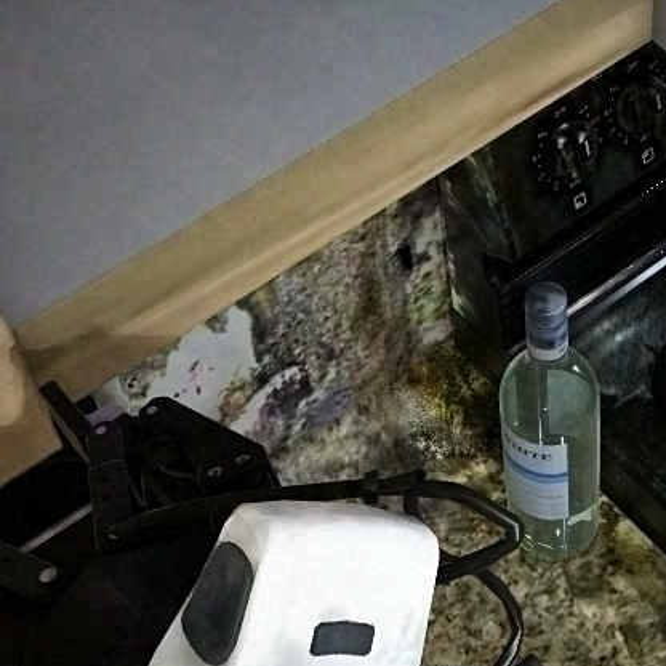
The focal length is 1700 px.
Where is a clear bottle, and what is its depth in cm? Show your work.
Location: (535, 449)
Endpoints: (502, 438), (600, 438)
Apparent span = 600 - 502 = 98 px
True span ≈ 7.4 cm
Distance from the camera = focal length · true span / apparent span = 1700 · 7.4 / 98 = 128.4 cm
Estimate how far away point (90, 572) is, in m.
0.510
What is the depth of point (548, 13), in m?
0.852
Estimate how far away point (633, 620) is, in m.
1.360
